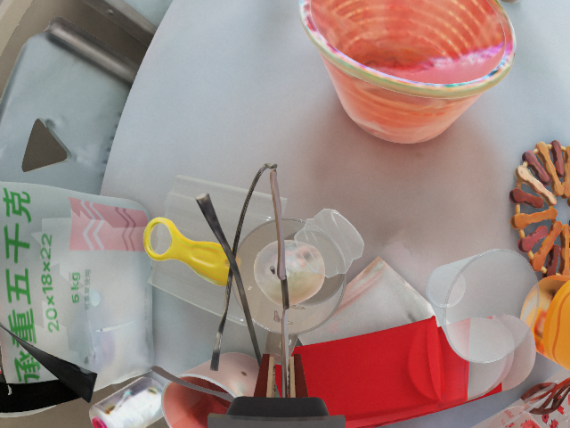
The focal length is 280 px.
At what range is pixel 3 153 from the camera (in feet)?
0.760

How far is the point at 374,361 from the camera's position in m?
0.212

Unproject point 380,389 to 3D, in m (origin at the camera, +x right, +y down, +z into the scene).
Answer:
(0.087, 0.158, 0.206)

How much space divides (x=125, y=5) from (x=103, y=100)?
17.9cm

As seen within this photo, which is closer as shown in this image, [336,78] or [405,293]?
[336,78]

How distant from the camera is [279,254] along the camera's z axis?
0.405ft

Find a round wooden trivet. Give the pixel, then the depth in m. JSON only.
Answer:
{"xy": [517, 199], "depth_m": 0.216}

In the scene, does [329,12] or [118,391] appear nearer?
[329,12]

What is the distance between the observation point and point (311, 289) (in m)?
0.201

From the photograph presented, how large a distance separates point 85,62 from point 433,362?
58.0 cm

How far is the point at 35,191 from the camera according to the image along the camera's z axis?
17.0 centimetres

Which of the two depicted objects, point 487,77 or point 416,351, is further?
point 416,351

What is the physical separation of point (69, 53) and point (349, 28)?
0.394m

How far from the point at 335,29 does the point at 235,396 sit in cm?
34.2

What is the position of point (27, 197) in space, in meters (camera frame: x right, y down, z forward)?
(-0.207, -0.013, 0.155)

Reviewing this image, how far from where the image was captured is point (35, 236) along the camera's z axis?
0.521ft

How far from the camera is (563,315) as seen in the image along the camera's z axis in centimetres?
13.6

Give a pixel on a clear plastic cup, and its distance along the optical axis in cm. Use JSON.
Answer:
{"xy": [507, 296], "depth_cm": 15.7}

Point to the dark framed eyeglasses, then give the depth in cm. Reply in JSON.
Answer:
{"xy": [207, 207], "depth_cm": 15.2}

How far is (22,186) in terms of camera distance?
0.529ft
